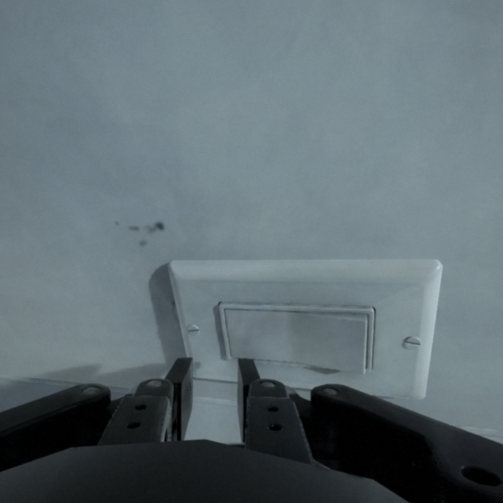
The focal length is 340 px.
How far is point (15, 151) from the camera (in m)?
0.158
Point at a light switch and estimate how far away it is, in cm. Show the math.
Location: (310, 335)
Edges: (228, 338), (366, 343)
Apparent size = sqrt((366 - 228)^2 + (343 - 338)^2) = 138 px
Real size: about 6.0 cm
Depth = focal length * real size / apparent size = 340 * 6.0 / 138 = 14.8 cm
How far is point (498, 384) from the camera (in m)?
0.146
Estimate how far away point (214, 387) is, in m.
0.190
